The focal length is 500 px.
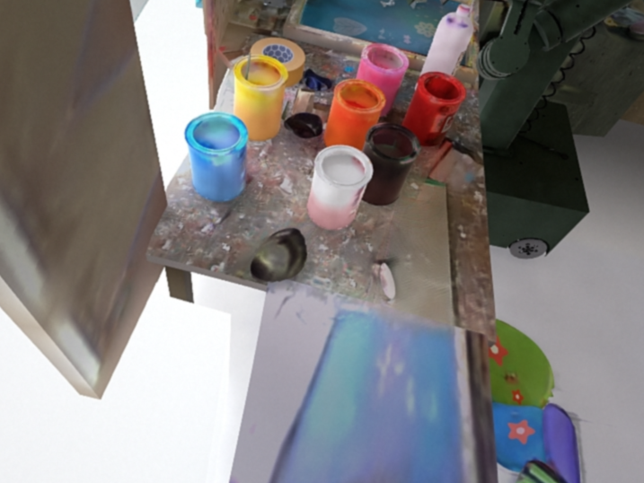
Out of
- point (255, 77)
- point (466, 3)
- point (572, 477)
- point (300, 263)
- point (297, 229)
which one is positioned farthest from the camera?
point (466, 3)

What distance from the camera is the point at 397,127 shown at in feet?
3.439

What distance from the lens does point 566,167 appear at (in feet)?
5.696

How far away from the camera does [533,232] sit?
1.743 meters

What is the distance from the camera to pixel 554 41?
35.97 inches

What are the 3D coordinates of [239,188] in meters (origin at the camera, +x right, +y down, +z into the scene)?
(-0.172, -0.111, 1.034)

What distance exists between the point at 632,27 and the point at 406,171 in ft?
5.183

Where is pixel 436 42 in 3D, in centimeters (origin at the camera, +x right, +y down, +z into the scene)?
(27.5, -47.7, 120.7)

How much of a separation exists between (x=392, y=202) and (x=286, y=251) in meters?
0.289

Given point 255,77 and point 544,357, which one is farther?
point 544,357

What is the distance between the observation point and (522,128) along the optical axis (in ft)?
5.958

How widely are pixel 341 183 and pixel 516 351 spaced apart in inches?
41.08

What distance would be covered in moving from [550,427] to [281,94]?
1.240 metres

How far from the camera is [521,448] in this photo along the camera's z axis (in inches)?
57.86

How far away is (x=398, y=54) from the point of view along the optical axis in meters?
1.201

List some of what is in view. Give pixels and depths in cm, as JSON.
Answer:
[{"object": "white plastic bottle", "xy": [448, 30], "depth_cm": 116.8}, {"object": "blue ink can", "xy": [210, 162], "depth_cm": 93.8}, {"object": "white ink can", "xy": [343, 165], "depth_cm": 98.9}, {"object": "red ink can", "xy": [441, 87], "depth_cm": 121.1}]

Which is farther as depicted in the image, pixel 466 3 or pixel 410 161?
pixel 466 3

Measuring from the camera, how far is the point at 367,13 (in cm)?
151.9
